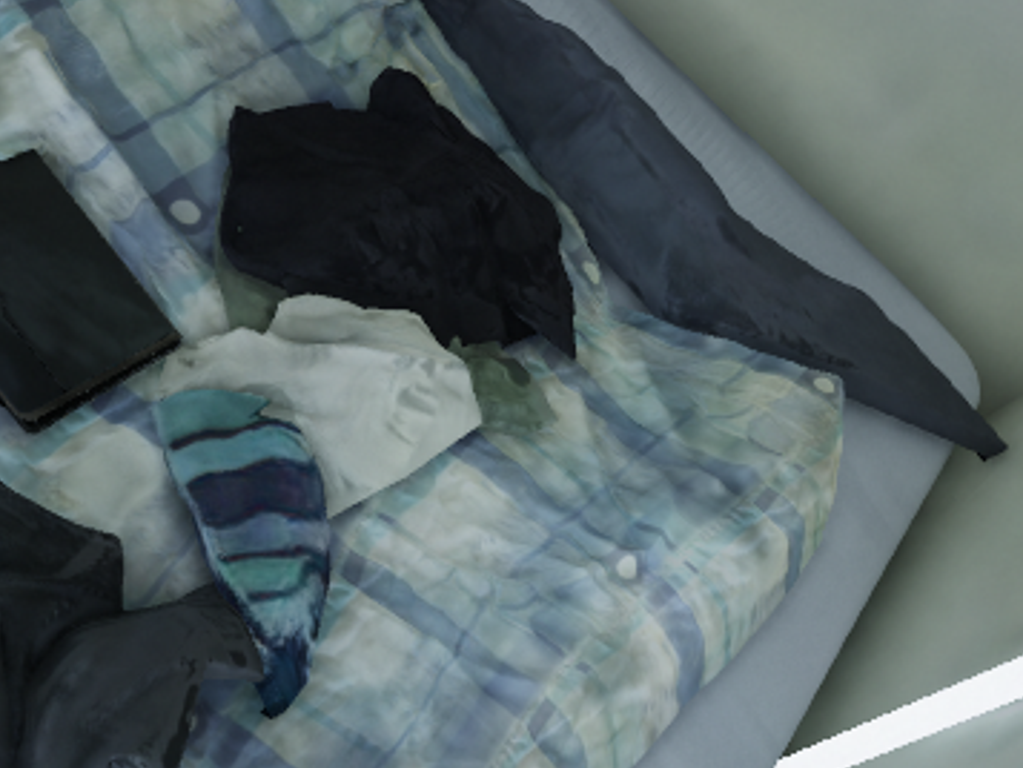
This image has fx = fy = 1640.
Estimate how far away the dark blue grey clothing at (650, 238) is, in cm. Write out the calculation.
Real size ≈ 18.3 cm
Edges: (618, 275), (707, 175)
Size in pixels = √((707 − 618)² + (275 − 175)²) = 134 px
Distance = focal length × real size / size in pixels = 1640 × 18.3 / 134 = 224.0 cm
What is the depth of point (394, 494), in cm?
187.4
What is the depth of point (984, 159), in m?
2.404
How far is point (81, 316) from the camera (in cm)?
178.8
